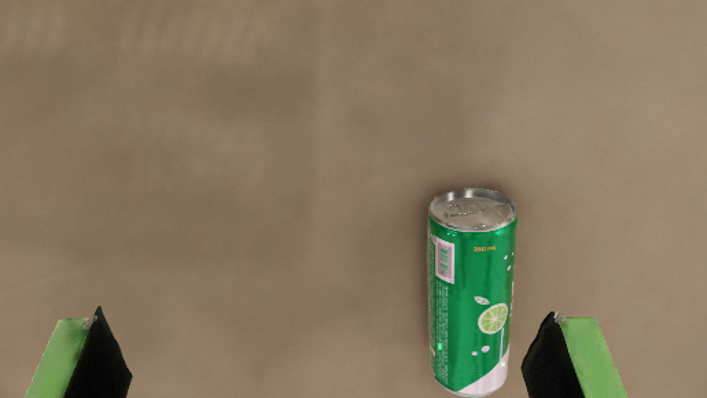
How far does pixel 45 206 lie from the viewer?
0.33 m

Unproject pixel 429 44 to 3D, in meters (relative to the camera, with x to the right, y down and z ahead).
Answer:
(0.042, -0.087, 0.292)

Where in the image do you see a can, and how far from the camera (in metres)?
[472, 244], 0.289 metres

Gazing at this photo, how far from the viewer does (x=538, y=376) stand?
0.343 feet

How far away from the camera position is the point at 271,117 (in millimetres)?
307

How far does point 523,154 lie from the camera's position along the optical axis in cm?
32.3

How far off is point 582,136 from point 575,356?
0.845 feet

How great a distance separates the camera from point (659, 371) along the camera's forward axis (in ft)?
1.33

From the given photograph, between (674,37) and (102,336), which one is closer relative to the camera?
(102,336)

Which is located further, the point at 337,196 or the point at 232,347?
the point at 232,347

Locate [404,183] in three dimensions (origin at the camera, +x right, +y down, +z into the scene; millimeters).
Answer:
(32, -10, 329)

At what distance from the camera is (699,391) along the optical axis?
1.371 feet

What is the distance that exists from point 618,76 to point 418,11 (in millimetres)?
123

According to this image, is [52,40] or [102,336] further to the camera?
[52,40]

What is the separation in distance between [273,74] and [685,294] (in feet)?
1.06

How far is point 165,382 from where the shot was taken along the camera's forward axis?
396mm

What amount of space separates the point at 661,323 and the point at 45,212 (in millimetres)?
439

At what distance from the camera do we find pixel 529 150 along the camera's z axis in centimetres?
32.2
